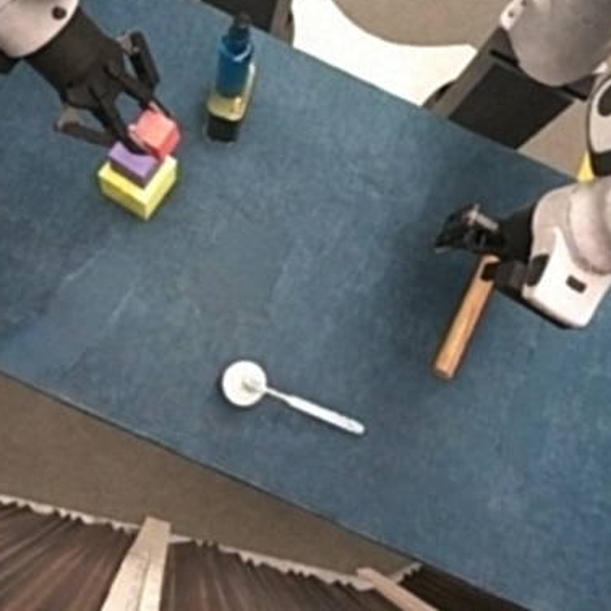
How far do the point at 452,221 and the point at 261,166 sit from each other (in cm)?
33.9

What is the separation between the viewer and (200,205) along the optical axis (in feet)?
3.275

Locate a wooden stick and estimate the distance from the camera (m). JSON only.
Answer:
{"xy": [449, 357], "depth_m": 0.998}

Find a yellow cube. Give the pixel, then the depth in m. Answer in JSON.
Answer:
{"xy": [119, 187], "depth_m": 0.911}

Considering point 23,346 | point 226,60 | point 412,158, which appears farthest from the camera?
point 412,158

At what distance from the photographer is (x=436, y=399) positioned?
39.81 inches

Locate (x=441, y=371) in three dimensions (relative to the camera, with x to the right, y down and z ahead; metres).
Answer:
(0.180, 0.086, 0.993)

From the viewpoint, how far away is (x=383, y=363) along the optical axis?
1006mm

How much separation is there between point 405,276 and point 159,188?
0.359 metres

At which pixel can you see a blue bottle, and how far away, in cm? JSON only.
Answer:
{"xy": [234, 75], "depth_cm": 87.3}

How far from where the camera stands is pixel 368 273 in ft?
3.364

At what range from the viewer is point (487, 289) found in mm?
1027

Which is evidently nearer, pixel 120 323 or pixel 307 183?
pixel 120 323

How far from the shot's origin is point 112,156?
0.865m

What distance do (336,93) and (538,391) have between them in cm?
51.2

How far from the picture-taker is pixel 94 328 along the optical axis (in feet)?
3.098

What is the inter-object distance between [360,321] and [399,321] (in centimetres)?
5.5

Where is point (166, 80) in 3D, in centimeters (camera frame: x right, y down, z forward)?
(-19.8, -32.1, 102.1)

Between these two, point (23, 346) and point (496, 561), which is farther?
point (496, 561)

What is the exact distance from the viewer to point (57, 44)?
65.1cm
